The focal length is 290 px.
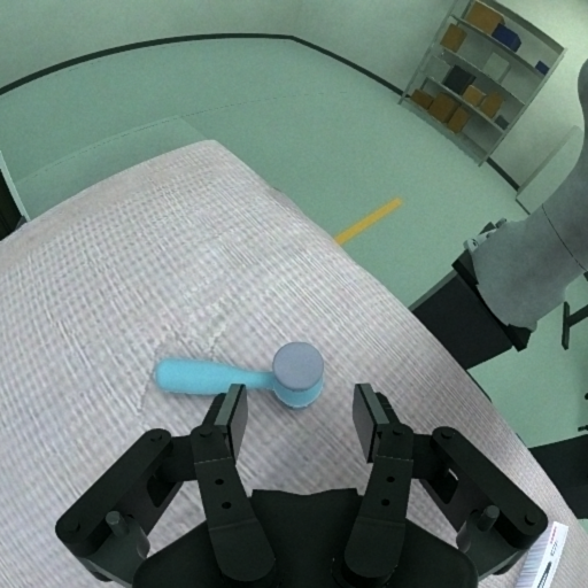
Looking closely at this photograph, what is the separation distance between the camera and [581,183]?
0.199 m

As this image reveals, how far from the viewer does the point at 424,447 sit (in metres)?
0.091

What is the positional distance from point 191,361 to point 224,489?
14.6cm

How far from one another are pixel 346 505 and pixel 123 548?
0.064 m

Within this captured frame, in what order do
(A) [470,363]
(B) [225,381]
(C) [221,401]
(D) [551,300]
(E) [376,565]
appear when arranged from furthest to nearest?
(A) [470,363] → (D) [551,300] → (B) [225,381] → (C) [221,401] → (E) [376,565]

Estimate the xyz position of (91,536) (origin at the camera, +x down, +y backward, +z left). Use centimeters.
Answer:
(6.3, -4.4, 5.3)

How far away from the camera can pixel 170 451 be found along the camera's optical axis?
0.088m

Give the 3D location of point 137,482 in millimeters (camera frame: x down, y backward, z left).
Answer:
(58, -68, 48)

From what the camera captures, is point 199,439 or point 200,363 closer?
point 199,439

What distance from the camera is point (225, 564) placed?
4.0 cm

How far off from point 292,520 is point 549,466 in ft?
2.342

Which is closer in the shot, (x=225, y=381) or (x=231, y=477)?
(x=231, y=477)

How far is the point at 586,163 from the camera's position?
0.188 meters

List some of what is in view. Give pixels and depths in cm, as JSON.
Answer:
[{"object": "teal toy hammer", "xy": [288, 374], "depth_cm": 16.7}]

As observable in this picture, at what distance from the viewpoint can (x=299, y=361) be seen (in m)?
0.171

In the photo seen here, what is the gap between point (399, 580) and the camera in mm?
39

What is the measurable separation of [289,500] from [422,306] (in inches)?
16.91

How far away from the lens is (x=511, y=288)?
1.028 feet
